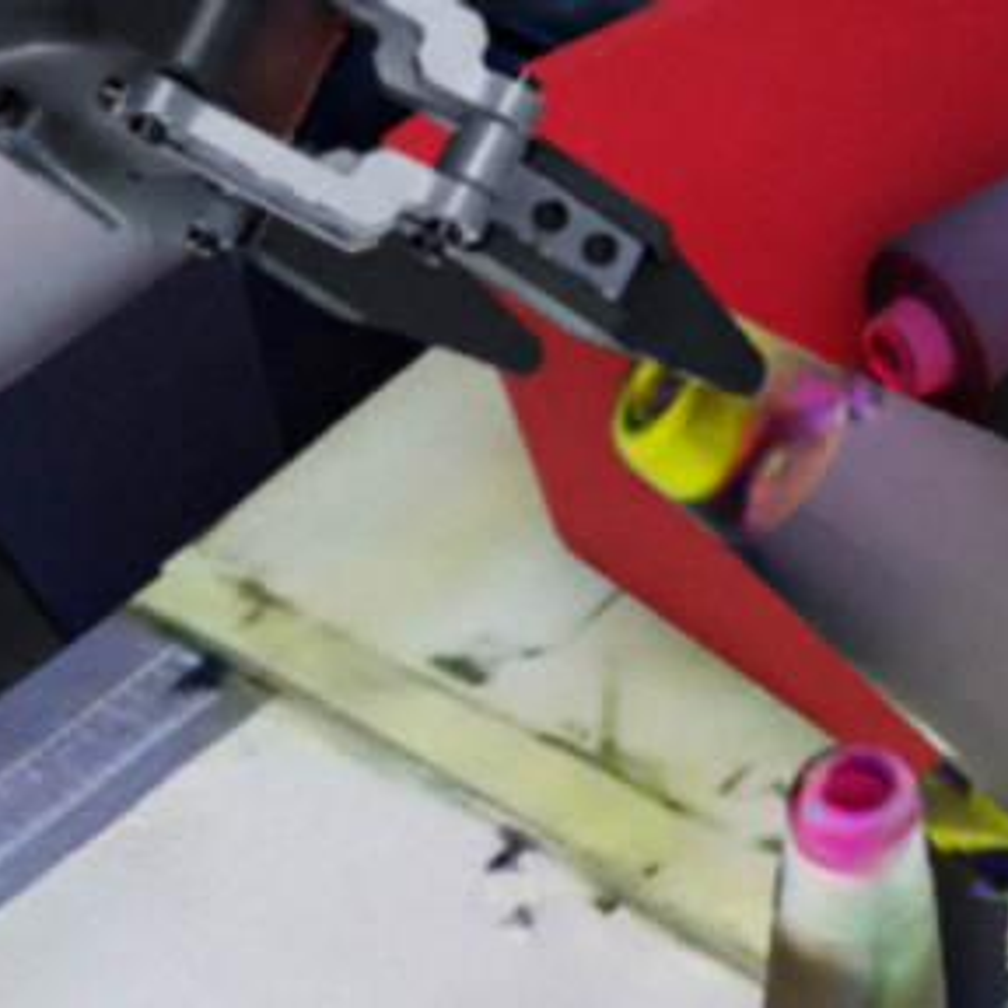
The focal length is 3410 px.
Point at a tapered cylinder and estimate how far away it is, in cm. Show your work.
Position in the image: (883, 911)
Edges: (777, 876), (930, 876)
Span in the image = 930 - 777 = 153 px
Actual span ≈ 3.1 cm
Depth = focal length · actual span / span in the image = 3410 · 3.1 / 153 = 69.1 cm
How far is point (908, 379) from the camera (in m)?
0.988
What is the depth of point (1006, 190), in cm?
99.6
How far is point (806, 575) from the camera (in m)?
0.591
